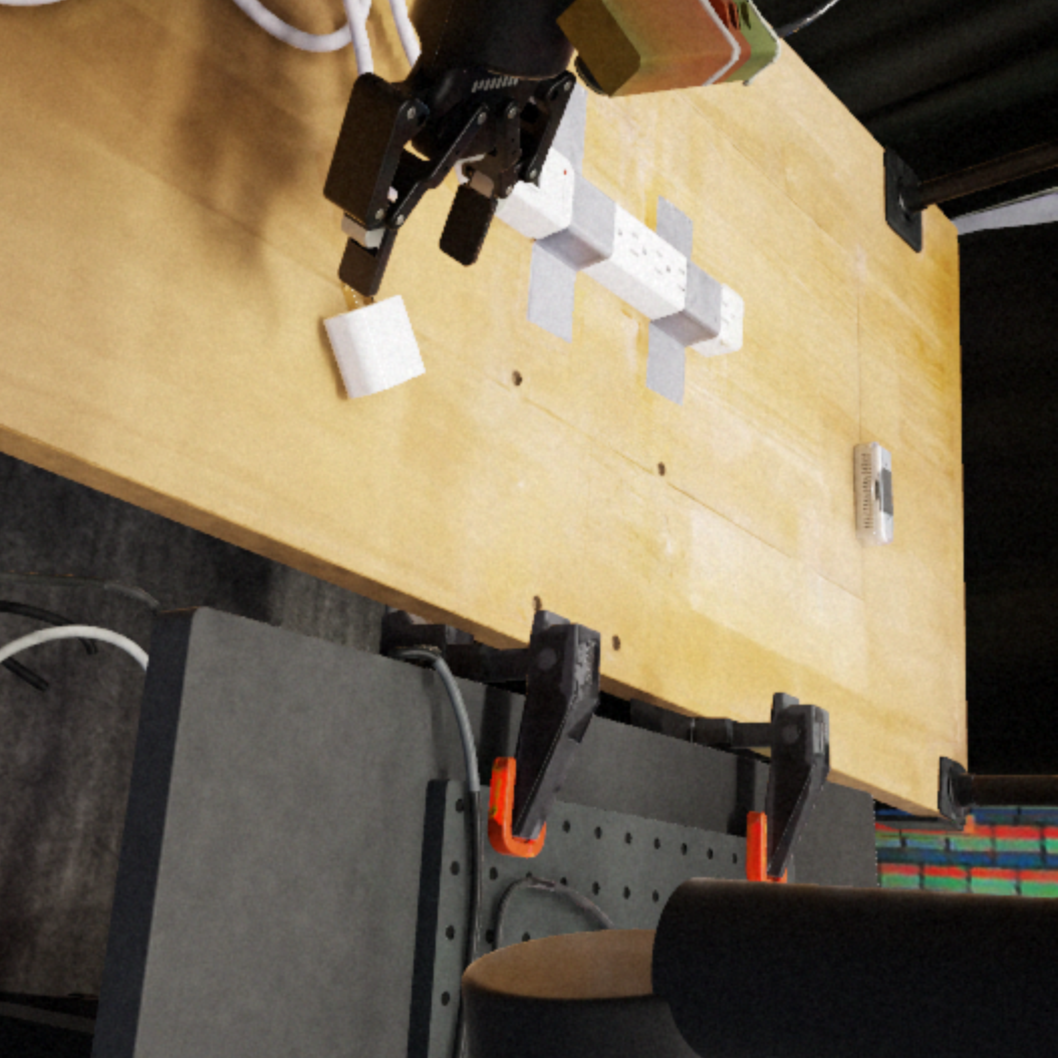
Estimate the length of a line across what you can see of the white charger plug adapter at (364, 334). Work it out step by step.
Actual size ≈ 4.3 cm
Endpoints: (331, 346), (409, 320)
Size in the image = √((409 − 331)² + (346 − 320)²) = 82 px
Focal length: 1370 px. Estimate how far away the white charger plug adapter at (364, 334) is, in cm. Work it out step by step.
Distance from the camera = focal length × actual size / size in the image = 1370 × 4.3 / 82 = 71.8 cm
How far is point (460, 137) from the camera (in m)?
0.60
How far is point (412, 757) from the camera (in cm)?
59.1
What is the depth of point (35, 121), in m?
0.58
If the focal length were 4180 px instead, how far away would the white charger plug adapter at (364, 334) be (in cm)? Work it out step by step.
Distance from the camera = focal length × actual size / size in the image = 4180 × 4.3 / 82 = 219.2 cm
